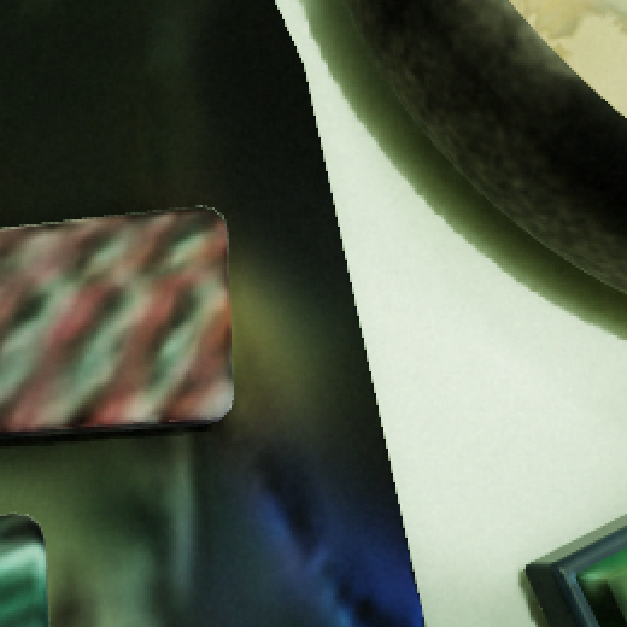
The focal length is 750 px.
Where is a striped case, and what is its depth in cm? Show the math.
Location: (150, 338)
Edge pixels: (35, 224), (49, 433)
Span in pixels = √((49 - 35)² + (433 - 224)²) = 209 px
Actual span ≈ 6.2 cm
Distance from the camera = focal length · actual span / span in pixels = 750 · 6.2 / 209 = 22.2 cm
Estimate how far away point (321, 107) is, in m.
0.294
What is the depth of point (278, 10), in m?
0.306
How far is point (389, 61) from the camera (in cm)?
28.4
